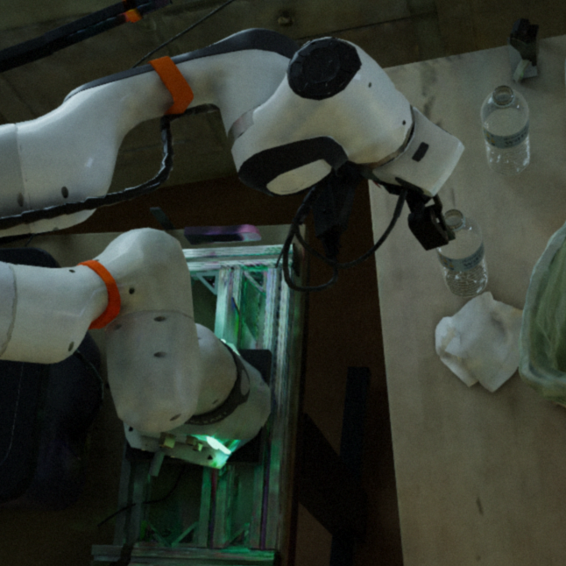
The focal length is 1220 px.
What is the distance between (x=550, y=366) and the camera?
56.36 inches

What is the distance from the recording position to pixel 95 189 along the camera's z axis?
1195 mm

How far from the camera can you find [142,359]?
1.40 metres

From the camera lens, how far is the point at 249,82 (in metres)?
1.24

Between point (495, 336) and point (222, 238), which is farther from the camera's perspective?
point (222, 238)

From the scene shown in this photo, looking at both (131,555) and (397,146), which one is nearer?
(397,146)

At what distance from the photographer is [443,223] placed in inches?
54.76

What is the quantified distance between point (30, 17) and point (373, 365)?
1.01m

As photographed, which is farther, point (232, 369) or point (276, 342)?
point (276, 342)

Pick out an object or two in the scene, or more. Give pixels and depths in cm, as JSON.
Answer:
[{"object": "clear water bottle", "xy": [462, 253], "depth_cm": 154.7}, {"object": "white crumpled tissue", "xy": [476, 339], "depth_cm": 161.9}]

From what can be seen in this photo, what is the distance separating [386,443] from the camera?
8.365ft

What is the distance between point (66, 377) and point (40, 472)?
6.22 inches

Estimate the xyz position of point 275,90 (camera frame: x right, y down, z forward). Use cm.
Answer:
(-0.8, -19.3, 123.6)

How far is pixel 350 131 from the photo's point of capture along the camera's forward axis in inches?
47.40

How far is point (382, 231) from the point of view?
174.8 cm

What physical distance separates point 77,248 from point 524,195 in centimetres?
73.4

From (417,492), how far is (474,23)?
3.642 ft

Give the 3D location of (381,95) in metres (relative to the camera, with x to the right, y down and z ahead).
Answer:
(0.095, -0.181, 1.196)
